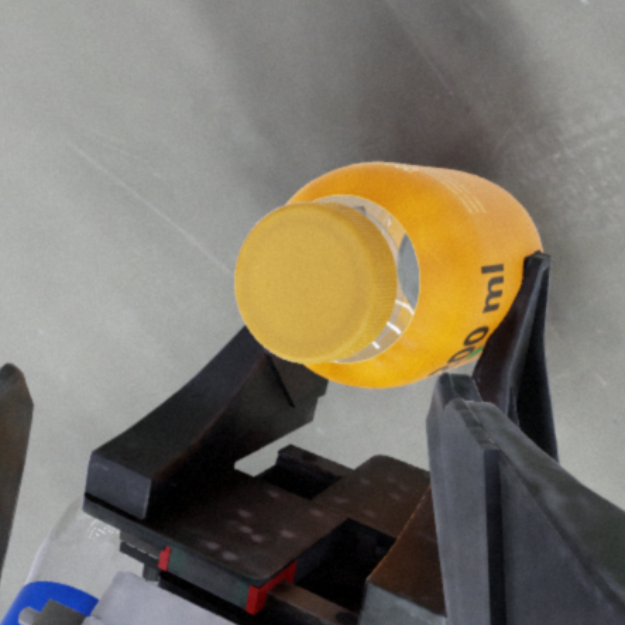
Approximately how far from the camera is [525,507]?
107 mm

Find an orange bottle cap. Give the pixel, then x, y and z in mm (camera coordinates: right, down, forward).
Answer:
(332,305), at (4, -2, 255)

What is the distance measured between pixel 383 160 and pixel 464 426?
0.811 feet

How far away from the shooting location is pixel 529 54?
1.065ft

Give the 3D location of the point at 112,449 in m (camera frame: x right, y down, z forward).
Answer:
(-0.056, 0.038, 0.296)

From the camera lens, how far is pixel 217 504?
0.308 metres

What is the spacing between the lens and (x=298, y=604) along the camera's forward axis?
0.278 m

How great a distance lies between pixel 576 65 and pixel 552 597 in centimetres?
25.1

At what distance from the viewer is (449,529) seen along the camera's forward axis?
0.135 meters

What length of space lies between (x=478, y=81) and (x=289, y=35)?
62mm

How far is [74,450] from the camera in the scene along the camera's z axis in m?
0.531

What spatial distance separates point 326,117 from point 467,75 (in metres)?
0.051

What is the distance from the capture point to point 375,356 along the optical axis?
276mm

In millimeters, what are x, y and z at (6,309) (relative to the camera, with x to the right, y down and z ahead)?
(-139, -1, 476)

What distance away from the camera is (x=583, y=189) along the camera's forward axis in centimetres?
34.9
